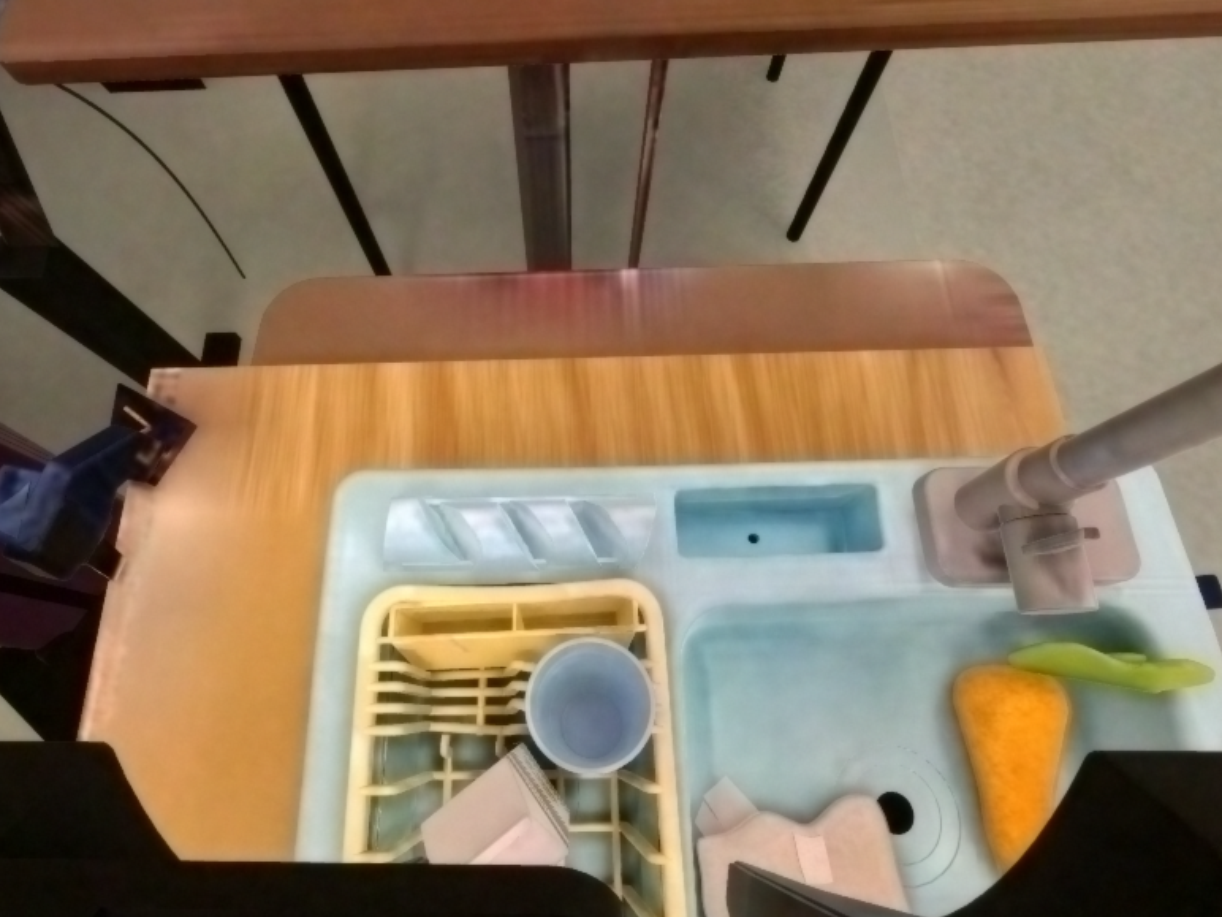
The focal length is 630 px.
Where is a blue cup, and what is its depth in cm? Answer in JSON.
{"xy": [610, 699], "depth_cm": 29.4}
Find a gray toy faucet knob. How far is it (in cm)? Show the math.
Pixel: (1034, 548)
Edge pixels: (1049, 515), (1049, 614)
Size in the image = 614 - 515 = 99 px
Real size ≈ 3.7 cm
Depth = focal length · real size / size in the image = 630 · 3.7 / 99 = 23.5 cm
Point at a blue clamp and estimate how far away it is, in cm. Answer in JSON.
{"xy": [64, 510], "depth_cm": 32.2}
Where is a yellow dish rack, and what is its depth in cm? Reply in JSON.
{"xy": [478, 627], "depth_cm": 31.4}
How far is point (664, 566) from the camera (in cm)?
28.7
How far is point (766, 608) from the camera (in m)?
0.29
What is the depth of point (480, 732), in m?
0.30
